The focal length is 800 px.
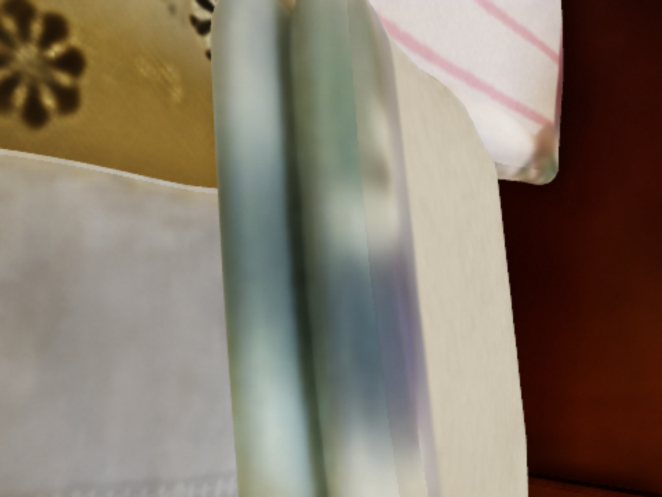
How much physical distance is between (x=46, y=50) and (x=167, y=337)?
108 millimetres

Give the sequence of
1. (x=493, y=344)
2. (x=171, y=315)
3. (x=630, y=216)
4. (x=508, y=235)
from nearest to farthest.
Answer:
1. (x=493, y=344)
2. (x=171, y=315)
3. (x=630, y=216)
4. (x=508, y=235)

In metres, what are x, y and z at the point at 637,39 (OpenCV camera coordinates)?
(0.193, -0.131, 0.500)

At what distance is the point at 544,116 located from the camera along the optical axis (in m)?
0.49

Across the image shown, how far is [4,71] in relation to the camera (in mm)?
260

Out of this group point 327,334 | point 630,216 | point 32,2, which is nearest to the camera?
point 327,334

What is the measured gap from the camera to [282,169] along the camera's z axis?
9.6cm

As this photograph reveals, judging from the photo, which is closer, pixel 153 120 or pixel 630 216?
pixel 153 120

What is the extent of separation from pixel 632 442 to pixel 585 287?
0.10 m

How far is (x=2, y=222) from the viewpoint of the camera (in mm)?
205

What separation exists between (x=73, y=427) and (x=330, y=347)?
154 mm

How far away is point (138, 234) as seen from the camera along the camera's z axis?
23.4 cm

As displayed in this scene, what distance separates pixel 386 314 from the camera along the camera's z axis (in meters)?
0.09

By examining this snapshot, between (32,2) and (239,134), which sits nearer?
(239,134)

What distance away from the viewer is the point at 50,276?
214mm

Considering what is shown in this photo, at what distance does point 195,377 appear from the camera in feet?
0.81

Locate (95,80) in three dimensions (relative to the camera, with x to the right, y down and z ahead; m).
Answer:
(-0.083, -0.059, 0.286)

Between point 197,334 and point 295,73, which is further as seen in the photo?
point 197,334

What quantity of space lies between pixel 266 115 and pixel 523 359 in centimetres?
45.9

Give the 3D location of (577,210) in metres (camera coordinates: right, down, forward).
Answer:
(0.158, -0.024, 0.513)

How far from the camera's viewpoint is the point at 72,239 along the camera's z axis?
21.9 centimetres

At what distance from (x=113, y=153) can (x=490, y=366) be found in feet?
0.62
